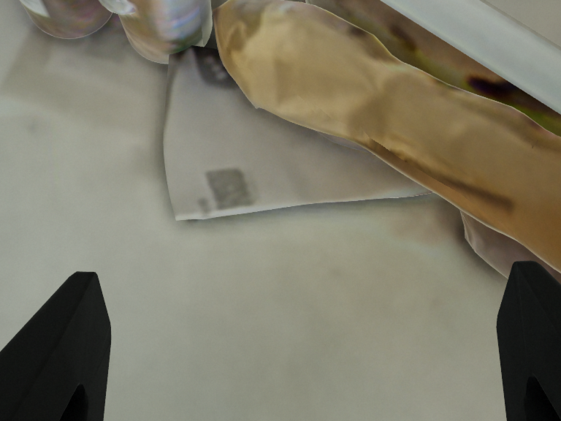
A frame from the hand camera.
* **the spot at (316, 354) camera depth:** 38.4 centimetres
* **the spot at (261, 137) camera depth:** 39.8 centimetres
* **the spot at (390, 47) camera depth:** 36.0 centimetres
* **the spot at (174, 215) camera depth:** 39.1 centimetres
